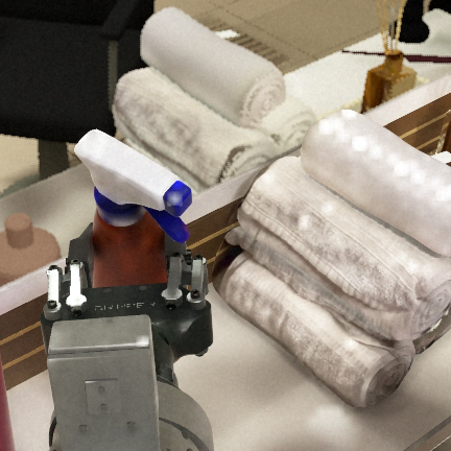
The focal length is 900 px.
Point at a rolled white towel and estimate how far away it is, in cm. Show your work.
Location: (359, 164)
Edge pixels: (378, 216), (417, 149)
Apparent size = √((417 − 378)² + (216 − 149)²) = 78 px
True size ≈ 7.6 cm
Depth = focal length × true size ÷ apparent size = 900 × 7.6 ÷ 78 = 87.7 cm
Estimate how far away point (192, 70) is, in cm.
86.4
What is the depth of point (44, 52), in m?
0.746
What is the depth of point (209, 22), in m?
0.844
